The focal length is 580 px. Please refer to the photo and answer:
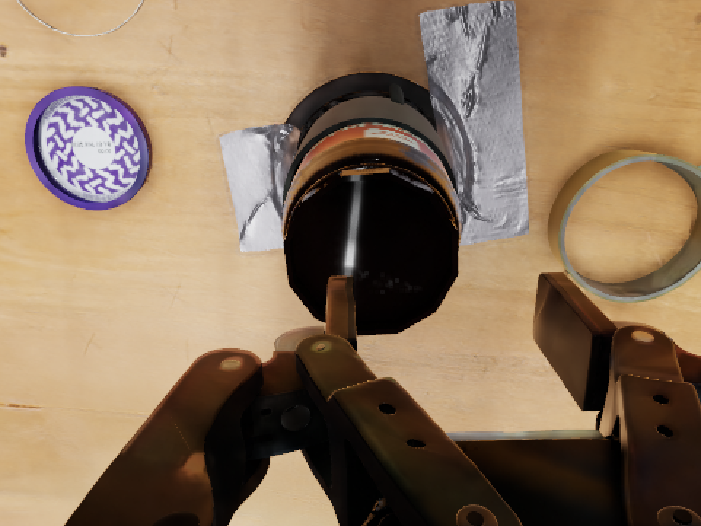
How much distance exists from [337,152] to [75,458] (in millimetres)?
321

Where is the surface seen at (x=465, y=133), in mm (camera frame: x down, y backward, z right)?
(-70, -314, 62)

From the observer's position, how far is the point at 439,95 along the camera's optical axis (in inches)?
12.01

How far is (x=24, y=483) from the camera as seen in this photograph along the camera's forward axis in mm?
414

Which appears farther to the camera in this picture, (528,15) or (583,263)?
(583,263)

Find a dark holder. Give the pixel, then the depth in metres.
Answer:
(375, 104), 0.276 metres

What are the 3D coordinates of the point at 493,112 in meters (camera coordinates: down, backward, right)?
(-0.080, -0.310, 0.076)

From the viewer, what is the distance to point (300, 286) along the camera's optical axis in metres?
0.21

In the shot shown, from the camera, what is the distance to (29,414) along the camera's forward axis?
1.286 ft

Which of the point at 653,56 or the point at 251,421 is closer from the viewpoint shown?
the point at 251,421

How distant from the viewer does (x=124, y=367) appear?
1.234 ft

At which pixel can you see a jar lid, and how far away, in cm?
[101, 134], 31.8 cm

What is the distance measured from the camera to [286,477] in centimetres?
40.5

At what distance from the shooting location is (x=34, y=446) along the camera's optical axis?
1.318 ft

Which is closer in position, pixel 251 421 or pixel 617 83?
pixel 251 421

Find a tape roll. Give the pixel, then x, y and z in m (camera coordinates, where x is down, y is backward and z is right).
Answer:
[694, 252], at (-0.006, -0.319, 0.188)

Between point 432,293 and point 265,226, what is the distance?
152 millimetres

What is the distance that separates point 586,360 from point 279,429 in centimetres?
7.3

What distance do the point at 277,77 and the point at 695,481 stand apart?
10.78 inches

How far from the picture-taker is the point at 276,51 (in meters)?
0.30
